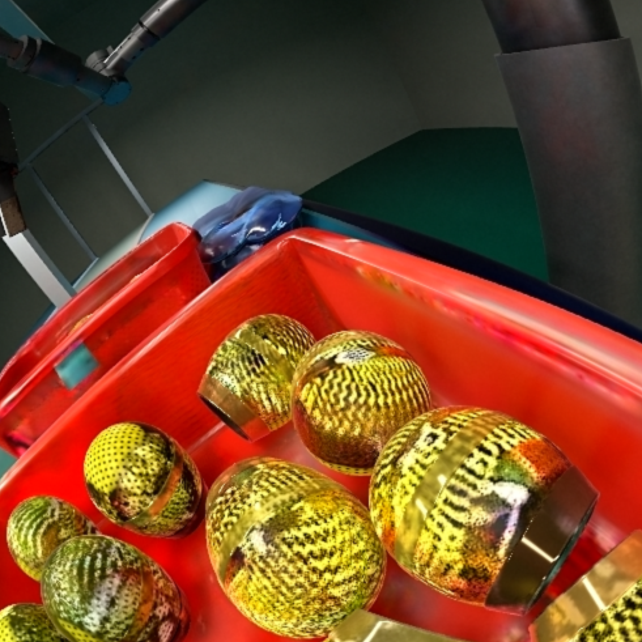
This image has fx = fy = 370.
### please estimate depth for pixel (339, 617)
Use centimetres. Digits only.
7.8

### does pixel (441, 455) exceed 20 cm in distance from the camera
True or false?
False

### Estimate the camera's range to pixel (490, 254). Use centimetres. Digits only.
150.2

